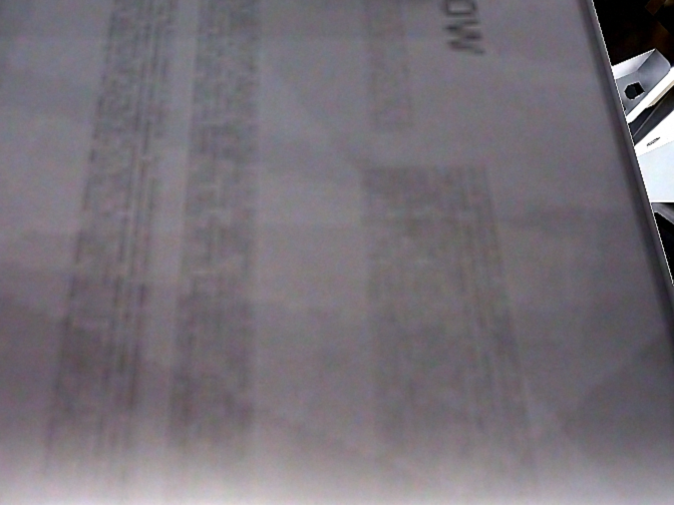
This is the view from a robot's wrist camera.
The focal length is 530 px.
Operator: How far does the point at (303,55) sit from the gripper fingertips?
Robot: About 1.2 inches.
